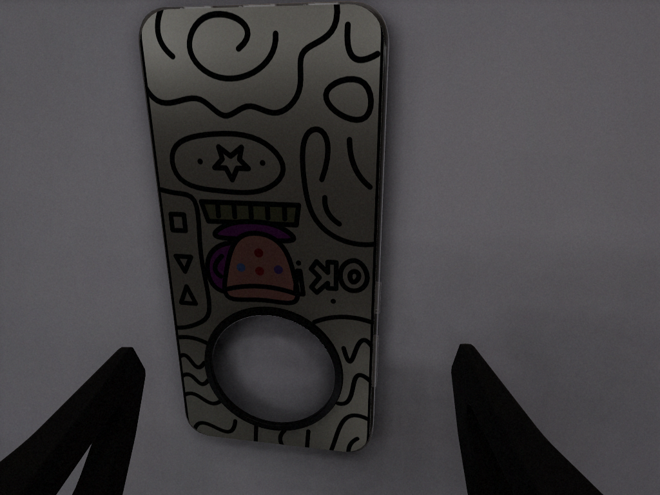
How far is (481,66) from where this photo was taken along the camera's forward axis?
0.139 metres

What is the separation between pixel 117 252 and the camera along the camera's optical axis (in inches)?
7.10

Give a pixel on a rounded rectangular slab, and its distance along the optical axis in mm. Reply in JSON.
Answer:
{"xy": [232, 144], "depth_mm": 148}

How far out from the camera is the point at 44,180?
17.5 centimetres

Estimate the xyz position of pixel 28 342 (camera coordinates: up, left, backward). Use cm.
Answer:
(-4.3, 13.8, -20.3)

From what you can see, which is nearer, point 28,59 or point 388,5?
point 388,5

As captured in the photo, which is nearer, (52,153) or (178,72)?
(178,72)

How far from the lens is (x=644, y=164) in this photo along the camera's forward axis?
0.460 ft

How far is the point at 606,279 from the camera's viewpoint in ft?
0.504

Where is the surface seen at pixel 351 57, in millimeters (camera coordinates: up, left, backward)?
(57, -6, -134)

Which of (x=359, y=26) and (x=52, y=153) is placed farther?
(x=52, y=153)

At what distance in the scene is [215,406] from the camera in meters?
0.184

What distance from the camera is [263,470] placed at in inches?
8.09

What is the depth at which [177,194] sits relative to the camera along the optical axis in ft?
0.514

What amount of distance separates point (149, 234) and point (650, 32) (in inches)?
7.09

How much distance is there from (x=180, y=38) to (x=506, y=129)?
10.7cm

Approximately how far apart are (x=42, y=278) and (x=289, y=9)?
0.494 feet

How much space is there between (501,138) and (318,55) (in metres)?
0.064
